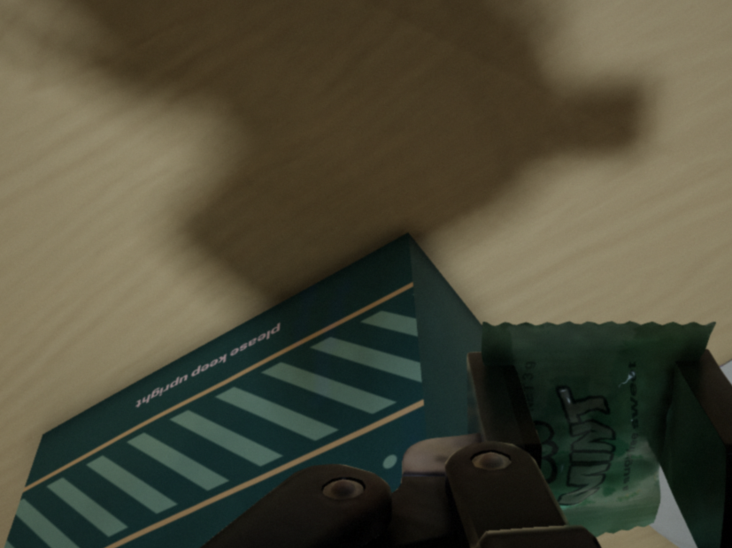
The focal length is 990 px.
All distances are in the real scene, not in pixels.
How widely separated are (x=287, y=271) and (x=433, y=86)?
0.104 meters

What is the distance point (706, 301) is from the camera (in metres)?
0.434

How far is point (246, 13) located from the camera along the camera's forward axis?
0.358 metres

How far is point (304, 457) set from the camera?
35.0 centimetres

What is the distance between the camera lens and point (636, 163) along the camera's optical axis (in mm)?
394

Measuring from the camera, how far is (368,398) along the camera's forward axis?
0.352 metres

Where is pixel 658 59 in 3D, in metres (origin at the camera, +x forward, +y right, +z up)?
(0.368, 0.108, 0.080)

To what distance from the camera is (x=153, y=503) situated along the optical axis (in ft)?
1.252

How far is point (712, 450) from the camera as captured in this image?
13.7cm

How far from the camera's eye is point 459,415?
14.06 inches

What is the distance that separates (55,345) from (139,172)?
0.334 ft

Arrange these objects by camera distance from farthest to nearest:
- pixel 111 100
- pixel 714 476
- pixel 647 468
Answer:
pixel 111 100 > pixel 647 468 > pixel 714 476

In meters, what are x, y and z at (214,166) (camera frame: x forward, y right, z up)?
(0.394, -0.060, 0.043)

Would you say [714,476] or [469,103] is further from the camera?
[469,103]

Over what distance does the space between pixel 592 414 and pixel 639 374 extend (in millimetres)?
10

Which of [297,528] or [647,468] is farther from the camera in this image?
[647,468]

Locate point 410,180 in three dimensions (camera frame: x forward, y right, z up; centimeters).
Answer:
(39.8, 1.8, 3.7)

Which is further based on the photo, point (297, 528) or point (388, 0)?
point (388, 0)

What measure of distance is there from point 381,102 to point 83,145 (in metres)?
0.118

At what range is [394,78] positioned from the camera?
1.221 ft

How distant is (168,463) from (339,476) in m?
0.288

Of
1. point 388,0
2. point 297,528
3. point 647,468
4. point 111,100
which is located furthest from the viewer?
point 111,100

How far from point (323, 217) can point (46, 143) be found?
112 millimetres
